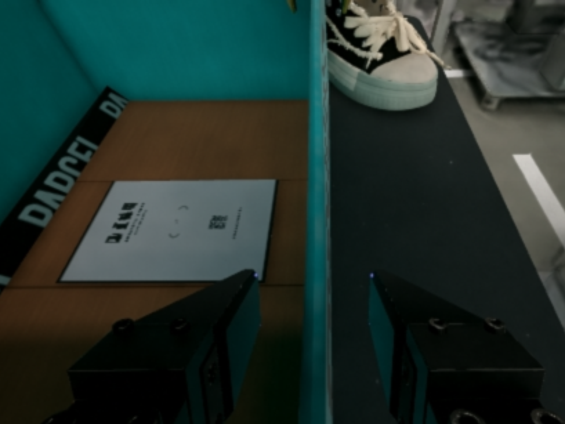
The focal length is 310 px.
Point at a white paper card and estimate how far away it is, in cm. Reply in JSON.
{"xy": [184, 220], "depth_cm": 28.1}
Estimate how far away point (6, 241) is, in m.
0.257
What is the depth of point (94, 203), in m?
0.297
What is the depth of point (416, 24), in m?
0.527
